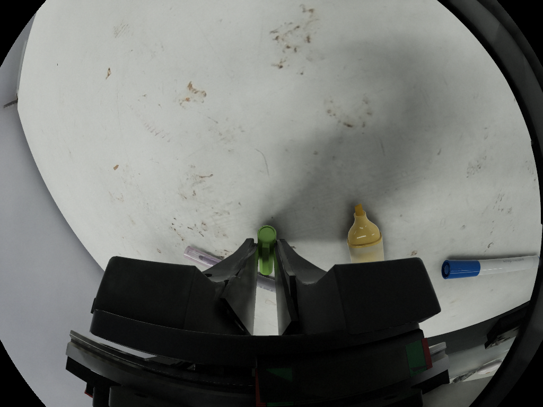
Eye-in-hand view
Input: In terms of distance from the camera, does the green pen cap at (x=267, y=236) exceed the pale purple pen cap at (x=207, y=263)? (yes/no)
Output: No
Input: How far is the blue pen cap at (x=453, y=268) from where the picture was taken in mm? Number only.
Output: 111
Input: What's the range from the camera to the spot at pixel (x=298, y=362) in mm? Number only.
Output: 24
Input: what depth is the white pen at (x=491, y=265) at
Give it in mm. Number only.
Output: 100
